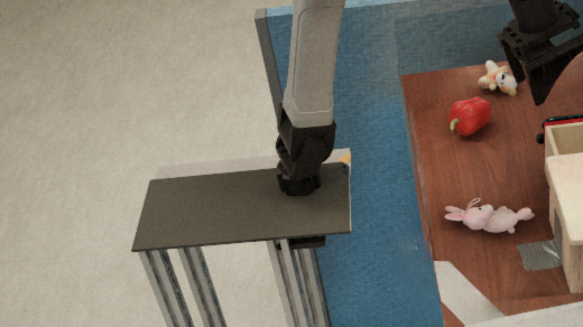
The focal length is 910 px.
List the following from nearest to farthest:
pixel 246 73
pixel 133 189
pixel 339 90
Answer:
pixel 339 90 < pixel 133 189 < pixel 246 73

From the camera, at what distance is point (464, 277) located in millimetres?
1148

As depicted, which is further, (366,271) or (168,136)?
(168,136)

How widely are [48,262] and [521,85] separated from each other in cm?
146.9

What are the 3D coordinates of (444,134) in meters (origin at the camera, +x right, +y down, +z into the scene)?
(0.234, -0.044, 1.379)

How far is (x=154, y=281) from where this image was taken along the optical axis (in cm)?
130.4

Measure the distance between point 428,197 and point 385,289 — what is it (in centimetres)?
68.6

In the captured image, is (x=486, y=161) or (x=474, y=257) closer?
(x=474, y=257)

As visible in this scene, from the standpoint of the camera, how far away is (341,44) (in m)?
1.55

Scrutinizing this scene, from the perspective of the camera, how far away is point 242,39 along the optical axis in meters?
3.17

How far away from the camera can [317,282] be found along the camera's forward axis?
4.984 feet

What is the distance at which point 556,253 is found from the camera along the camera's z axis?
114.9cm

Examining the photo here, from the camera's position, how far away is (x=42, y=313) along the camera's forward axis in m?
2.29

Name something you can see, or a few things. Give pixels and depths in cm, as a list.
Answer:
- cream plush dog [496,73]: 143.8 cm
- red bell pepper [473,120]: 134.1 cm
- pink rabbit [496,224]: 118.2 cm

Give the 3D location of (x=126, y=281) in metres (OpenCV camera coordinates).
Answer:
(-0.420, 0.301, 2.331)

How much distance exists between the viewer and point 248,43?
10.317ft

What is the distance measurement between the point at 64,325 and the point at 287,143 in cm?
122.4

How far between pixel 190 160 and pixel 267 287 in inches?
23.53
